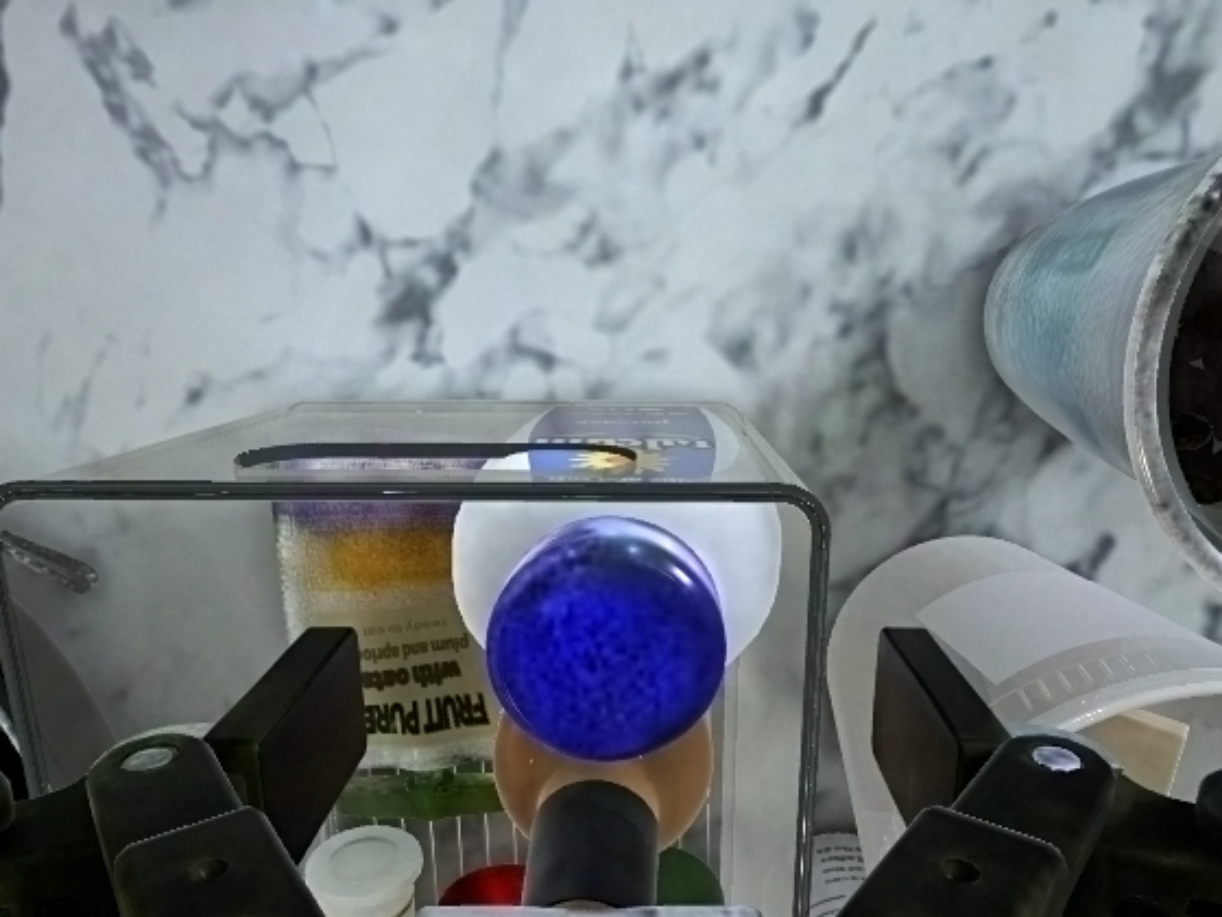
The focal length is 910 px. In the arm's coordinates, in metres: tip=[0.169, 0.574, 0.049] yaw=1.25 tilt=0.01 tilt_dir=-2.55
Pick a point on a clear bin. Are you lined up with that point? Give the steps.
Clear bin: at (169, 575)
Going straight down, the gripper lands at: (637, 476)
Offset right in the image ~ -0.108 m
Offset up in the image ~ -0.007 m
Image right, in the arm's axes = (cos(yaw), sin(yaw)) = (cos(1.25), sin(1.25)) = (0.315, 0.949)
Image up, in the arm's axes = (-sin(yaw), cos(yaw)) = (-0.949, 0.315)
Move = offset right * image right + offset up * image up = -0.108 * (0.315, 0.949) + (-0.007) * (-0.949, 0.315) = (-0.027, -0.105) m
Goal = tip + move = (0.169, 0.574) + (-0.027, -0.105) = (0.142, 0.469) m
Length of the move = sqrt((-0.027)**2 + (-0.105)**2) = 0.108 m
Lined up (within 0.02 m)? 0.108 >= 0.02, so no
